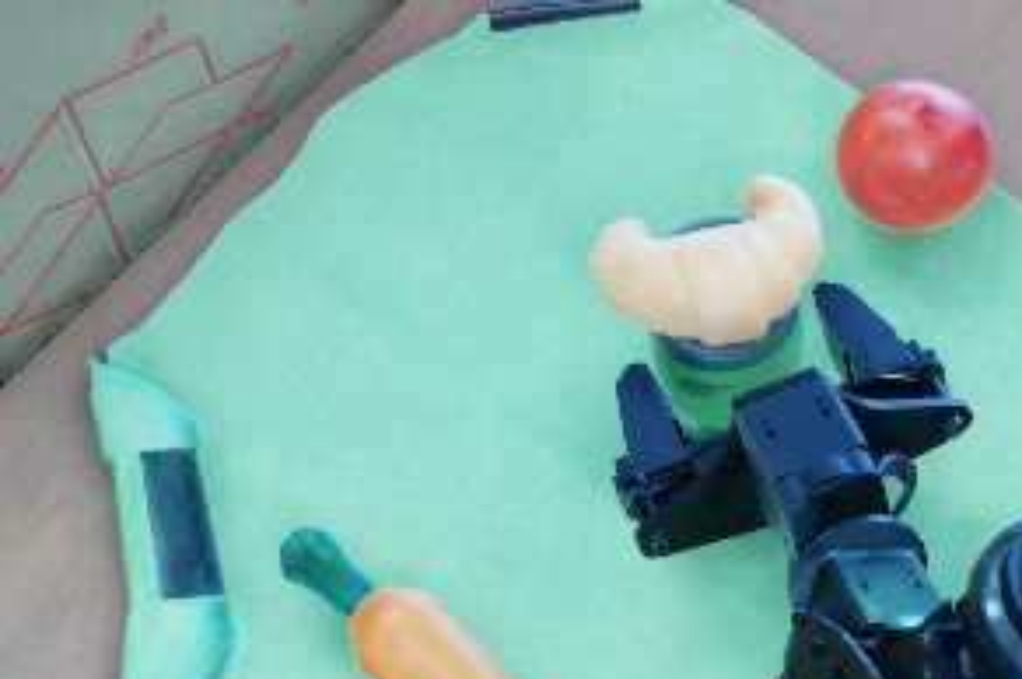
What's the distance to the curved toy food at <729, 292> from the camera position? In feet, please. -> 4.1 feet.
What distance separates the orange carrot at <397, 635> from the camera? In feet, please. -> 4.2 feet.
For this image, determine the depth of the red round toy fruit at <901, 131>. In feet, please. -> 4.3 feet.
